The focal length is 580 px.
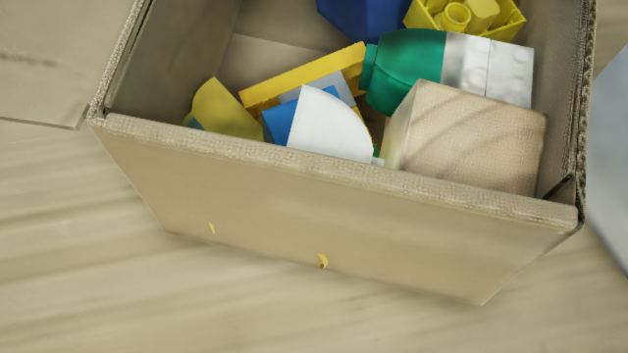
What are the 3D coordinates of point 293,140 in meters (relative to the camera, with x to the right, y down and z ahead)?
(-0.007, -0.012, 0.195)

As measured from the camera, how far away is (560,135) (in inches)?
7.89

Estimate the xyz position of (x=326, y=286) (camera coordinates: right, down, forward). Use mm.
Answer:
(6, 53, 279)

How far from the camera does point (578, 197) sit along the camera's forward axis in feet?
0.599

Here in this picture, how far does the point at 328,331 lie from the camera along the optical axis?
10.69 inches

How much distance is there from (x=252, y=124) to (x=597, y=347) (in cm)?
19.2

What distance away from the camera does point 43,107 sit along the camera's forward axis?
19.4 centimetres

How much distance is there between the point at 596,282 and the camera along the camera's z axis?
28.6 cm

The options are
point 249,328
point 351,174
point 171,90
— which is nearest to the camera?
point 351,174

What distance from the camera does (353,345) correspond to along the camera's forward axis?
270 mm

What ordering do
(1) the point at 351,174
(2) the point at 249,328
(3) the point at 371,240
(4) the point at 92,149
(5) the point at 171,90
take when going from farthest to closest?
(4) the point at 92,149, (2) the point at 249,328, (5) the point at 171,90, (3) the point at 371,240, (1) the point at 351,174

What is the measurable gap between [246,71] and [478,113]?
143mm

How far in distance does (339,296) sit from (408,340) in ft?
0.124

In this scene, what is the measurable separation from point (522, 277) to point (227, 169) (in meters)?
0.168

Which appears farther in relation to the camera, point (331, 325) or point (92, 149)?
point (92, 149)

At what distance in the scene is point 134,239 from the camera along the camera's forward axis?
0.284 meters

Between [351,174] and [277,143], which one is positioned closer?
[351,174]

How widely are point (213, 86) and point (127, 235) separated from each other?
8.4 centimetres

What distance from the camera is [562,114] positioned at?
20.4cm

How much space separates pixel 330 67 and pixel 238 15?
8.6 cm

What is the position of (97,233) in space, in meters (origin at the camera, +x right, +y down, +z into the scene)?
(-0.105, 0.028, 0.284)

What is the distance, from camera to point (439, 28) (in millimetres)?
272
